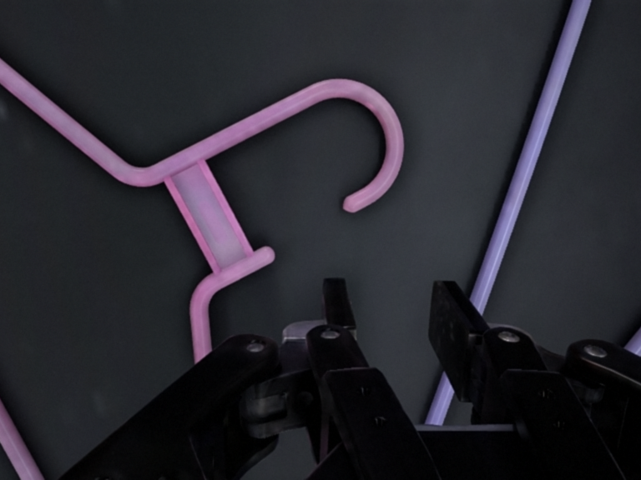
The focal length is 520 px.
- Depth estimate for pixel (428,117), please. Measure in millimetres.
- Approximately 217 millimetres.
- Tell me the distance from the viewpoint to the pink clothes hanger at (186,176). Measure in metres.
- About 0.201 metres.
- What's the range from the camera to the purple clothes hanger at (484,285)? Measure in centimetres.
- It's 21.9 centimetres away.
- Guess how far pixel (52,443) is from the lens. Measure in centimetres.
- It's roughly 20.6 centimetres from the lens.
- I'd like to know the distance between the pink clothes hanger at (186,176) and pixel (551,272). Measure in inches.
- That's roughly 6.4 inches.
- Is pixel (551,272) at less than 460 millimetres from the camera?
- yes
